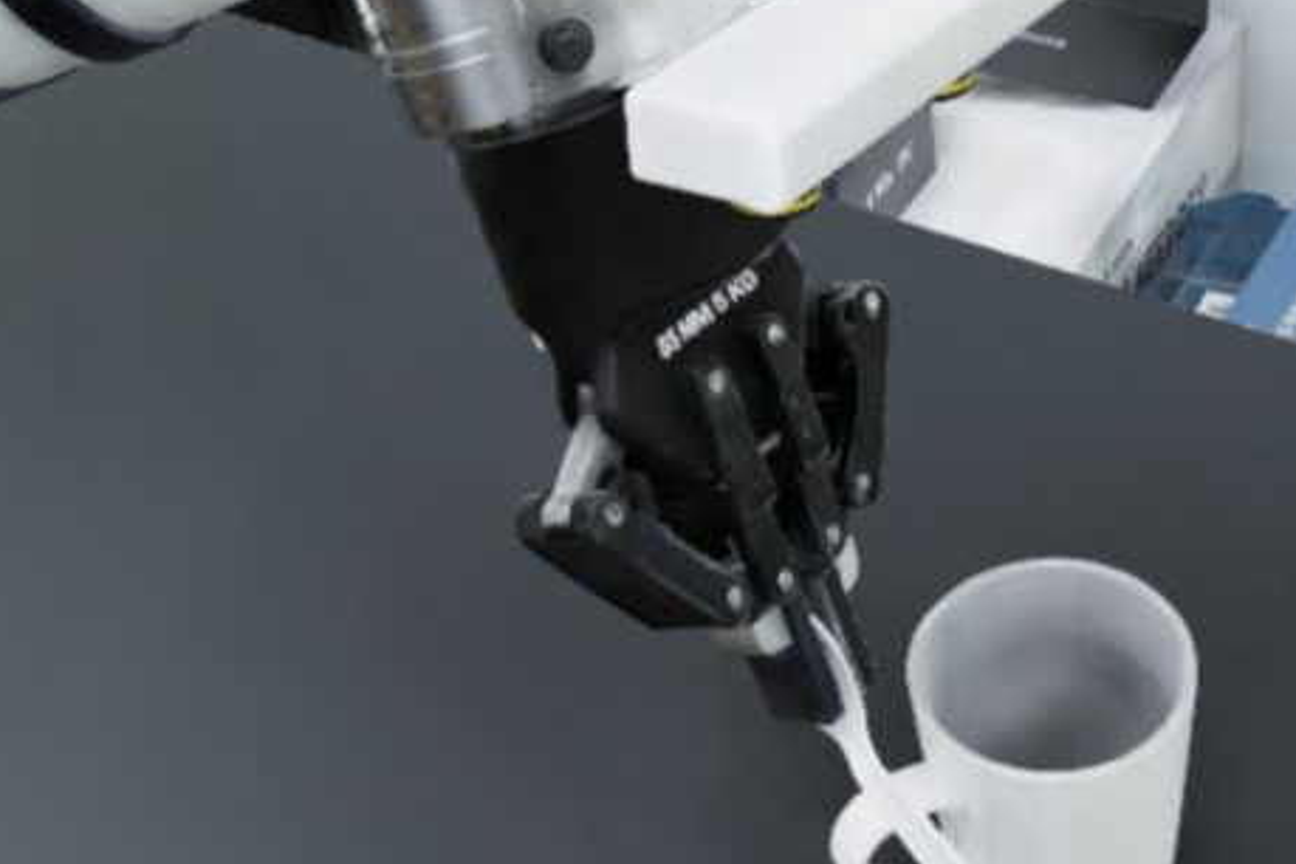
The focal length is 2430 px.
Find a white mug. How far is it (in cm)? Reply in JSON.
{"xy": [1023, 718], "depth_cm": 82.1}
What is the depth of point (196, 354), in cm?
111.4
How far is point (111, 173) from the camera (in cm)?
121.6
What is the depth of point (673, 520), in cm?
62.0
